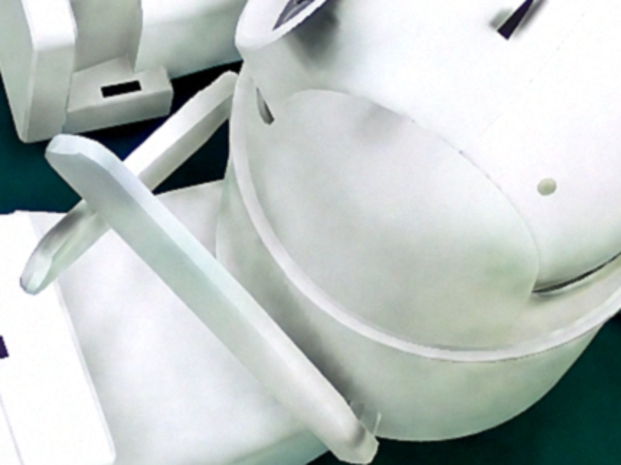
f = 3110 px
the surface at (x=2, y=218) z distance from camera	28.1 inches
depth of the surface at (x=484, y=390)	27.0 inches
the surface at (x=548, y=297) distance to camera	25.1 inches
line length the surface at (x=2, y=218) to the surface at (x=532, y=91)	6.4 inches
measured depth of the surface at (x=562, y=209)	24.0 inches
the surface at (x=468, y=255) camera depth	24.3 inches
